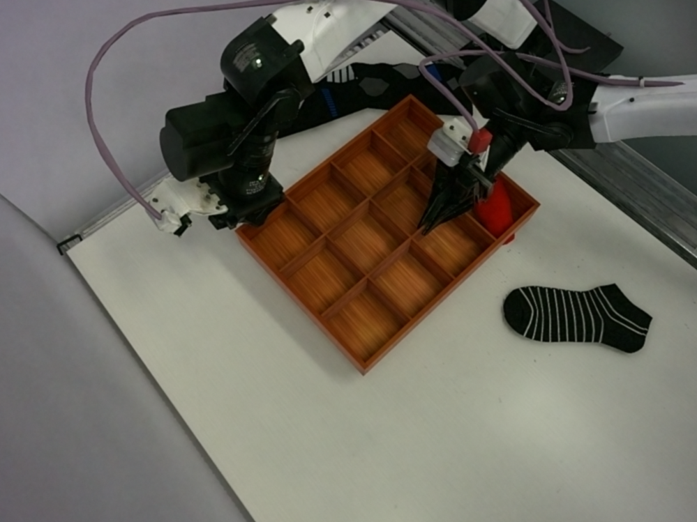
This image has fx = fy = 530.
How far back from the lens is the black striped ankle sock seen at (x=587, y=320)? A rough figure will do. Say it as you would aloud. seventy-five centimetres
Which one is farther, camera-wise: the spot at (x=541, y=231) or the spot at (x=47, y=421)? the spot at (x=541, y=231)
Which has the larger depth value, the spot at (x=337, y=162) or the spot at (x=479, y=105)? the spot at (x=337, y=162)
